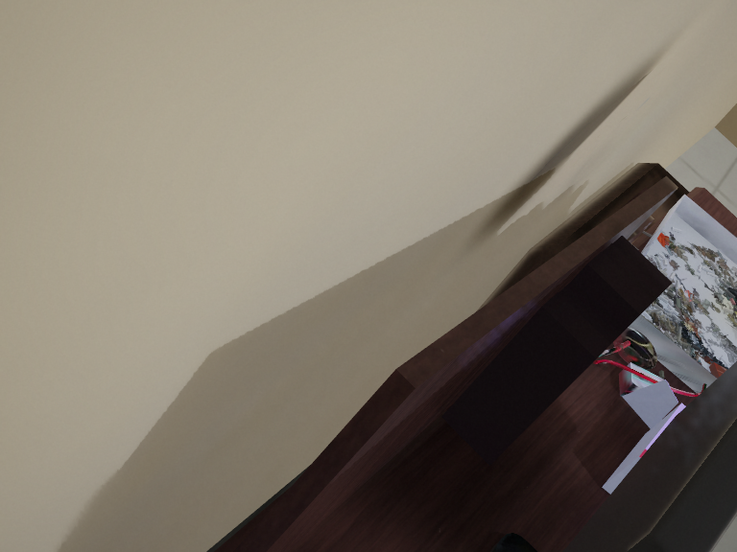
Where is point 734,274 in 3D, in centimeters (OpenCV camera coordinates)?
(52.1, -0.2, 192.2)

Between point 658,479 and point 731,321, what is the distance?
795 millimetres

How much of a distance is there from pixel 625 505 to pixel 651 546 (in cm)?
26.7

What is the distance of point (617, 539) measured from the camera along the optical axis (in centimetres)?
100.9

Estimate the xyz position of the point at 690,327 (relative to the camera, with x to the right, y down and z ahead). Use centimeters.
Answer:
(42.8, 6.8, 179.6)

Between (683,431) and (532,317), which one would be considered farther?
(532,317)

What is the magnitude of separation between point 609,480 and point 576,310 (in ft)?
0.82

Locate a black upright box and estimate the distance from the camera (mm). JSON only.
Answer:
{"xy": [511, 391], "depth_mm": 1421}

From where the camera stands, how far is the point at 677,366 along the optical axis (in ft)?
5.63

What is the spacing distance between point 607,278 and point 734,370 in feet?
0.52

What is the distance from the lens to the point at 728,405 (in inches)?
44.08

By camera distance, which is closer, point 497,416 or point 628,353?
point 497,416

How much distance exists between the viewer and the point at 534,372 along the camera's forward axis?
54.85 inches

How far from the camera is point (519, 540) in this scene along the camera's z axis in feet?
4.63

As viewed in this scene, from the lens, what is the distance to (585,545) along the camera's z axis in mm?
1151

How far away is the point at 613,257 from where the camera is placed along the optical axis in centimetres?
143.2

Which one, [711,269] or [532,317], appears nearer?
[532,317]

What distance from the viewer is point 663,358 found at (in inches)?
67.70
